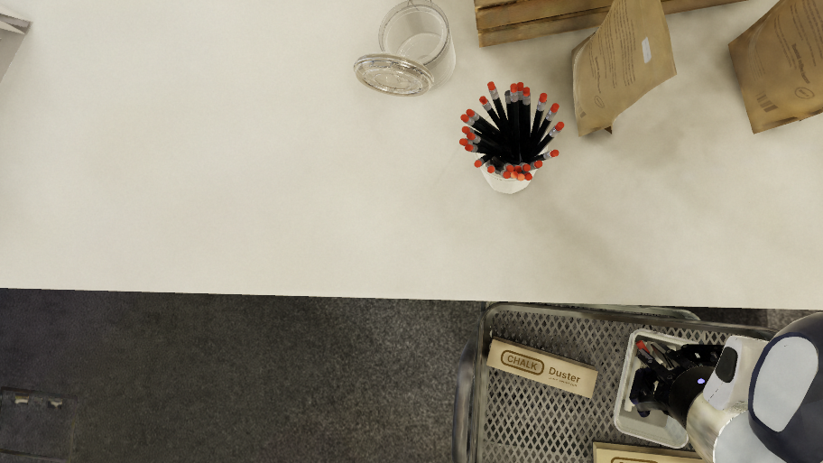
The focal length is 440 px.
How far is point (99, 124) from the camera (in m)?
0.746
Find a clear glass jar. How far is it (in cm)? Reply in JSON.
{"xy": [408, 39], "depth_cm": 64.6}
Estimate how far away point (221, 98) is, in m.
0.706
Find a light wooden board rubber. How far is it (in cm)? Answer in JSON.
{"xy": [568, 367], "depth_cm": 61.0}
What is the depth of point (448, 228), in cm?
61.1
